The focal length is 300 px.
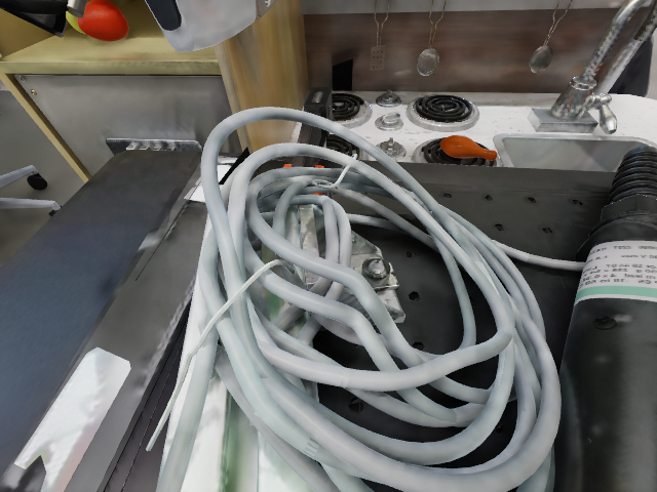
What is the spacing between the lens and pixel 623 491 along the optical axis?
6.9 centimetres

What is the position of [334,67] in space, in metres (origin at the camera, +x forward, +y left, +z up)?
(0.632, -0.011, 0.384)

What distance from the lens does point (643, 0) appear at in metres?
0.404

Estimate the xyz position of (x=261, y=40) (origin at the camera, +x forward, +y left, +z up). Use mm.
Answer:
(365, 84, 256)

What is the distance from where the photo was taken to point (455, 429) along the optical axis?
0.107m

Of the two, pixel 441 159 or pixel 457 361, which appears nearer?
pixel 457 361

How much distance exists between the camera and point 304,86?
62.0cm

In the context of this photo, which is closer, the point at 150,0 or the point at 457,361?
the point at 457,361

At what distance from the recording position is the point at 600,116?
0.497 metres

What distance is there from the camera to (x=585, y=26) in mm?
538

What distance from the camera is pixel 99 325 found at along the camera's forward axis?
0.146 meters

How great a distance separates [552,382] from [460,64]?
2.259 ft

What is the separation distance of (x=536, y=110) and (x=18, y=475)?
736 mm

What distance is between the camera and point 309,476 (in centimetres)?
6.5

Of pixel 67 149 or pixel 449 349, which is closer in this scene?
pixel 449 349

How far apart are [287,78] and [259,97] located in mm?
155

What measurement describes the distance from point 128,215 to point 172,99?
199 millimetres
